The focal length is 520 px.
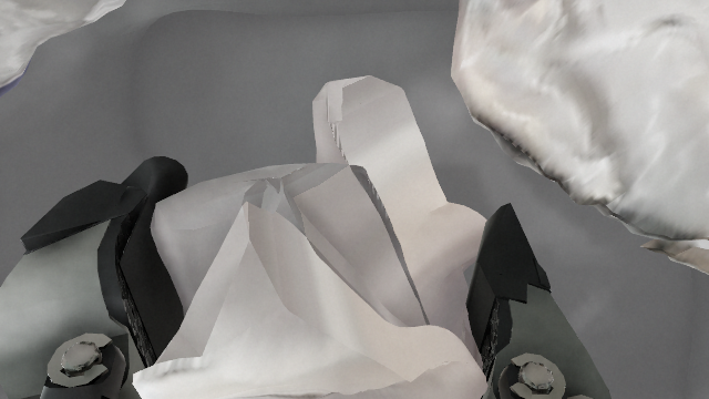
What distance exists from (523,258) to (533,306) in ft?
0.041

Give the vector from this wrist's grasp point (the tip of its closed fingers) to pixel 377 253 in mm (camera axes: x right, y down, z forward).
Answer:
(9, 5, -26)

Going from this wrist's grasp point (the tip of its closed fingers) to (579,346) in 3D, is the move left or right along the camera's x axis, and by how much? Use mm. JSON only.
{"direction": "right", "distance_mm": 46}

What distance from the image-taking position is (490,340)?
109mm

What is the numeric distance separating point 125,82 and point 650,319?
0.736 feet

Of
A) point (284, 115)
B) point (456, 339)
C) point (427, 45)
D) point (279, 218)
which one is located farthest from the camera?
point (284, 115)

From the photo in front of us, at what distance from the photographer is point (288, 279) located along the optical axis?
0.066m

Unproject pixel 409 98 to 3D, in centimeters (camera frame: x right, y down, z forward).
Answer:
(2.0, -3.7, 18.9)

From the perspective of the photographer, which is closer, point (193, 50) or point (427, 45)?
point (427, 45)

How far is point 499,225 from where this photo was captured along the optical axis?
11.9 centimetres

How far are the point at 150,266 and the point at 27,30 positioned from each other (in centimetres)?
7.8

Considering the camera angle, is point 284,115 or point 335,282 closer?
point 335,282

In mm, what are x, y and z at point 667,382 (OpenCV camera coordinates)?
(119, 70, 197)

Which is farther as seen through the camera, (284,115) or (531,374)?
(284,115)

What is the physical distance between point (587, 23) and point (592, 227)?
0.305 ft

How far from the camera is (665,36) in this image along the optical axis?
0.334ft

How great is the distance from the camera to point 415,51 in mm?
183

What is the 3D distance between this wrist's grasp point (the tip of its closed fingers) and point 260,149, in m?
0.090

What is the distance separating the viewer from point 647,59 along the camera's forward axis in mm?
104

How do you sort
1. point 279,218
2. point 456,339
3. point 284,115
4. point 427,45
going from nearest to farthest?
point 279,218 < point 456,339 < point 427,45 < point 284,115

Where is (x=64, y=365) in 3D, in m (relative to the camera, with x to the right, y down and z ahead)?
(-0.040, 0.023, 0.072)

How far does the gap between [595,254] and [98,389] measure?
0.559 ft

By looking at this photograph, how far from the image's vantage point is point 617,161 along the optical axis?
108 millimetres

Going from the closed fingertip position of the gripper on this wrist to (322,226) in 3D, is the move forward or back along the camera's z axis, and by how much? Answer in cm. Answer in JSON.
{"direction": "back", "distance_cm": 3.2}

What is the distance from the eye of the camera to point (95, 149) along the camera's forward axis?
21.0 cm

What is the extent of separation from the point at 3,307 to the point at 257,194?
0.042 m

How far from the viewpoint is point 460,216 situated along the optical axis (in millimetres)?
131
